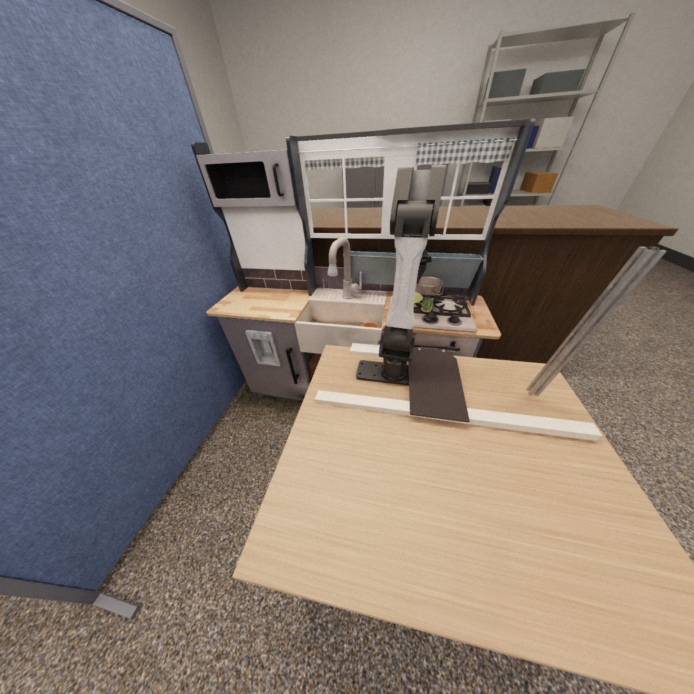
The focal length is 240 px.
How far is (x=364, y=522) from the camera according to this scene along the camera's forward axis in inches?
15.53

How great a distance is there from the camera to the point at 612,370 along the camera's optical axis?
1.329 m

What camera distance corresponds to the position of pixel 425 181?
1.583ft

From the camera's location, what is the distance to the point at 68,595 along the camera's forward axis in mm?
629

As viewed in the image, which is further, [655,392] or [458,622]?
[655,392]

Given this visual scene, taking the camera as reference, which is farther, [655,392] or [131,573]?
[655,392]

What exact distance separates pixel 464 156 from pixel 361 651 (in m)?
1.400

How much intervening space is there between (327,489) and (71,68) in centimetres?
109.7

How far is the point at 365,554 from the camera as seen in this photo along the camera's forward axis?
362mm

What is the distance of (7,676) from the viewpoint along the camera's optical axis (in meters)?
0.606

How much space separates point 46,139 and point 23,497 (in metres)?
0.805

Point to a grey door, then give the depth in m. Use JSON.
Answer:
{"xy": [272, 371], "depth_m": 1.116}

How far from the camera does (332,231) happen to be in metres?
1.045

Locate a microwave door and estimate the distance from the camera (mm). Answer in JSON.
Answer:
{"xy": [241, 180], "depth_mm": 809}

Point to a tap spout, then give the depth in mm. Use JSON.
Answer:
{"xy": [346, 245], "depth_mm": 864}

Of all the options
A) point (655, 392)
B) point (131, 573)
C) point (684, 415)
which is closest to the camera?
point (131, 573)

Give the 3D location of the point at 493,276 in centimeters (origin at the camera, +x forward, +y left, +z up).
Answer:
(104.3, -64.4, 30.6)

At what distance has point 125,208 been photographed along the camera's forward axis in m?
0.681

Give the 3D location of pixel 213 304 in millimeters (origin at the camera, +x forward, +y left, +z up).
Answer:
(1043, 593, 185)

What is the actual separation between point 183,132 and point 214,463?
1270 mm
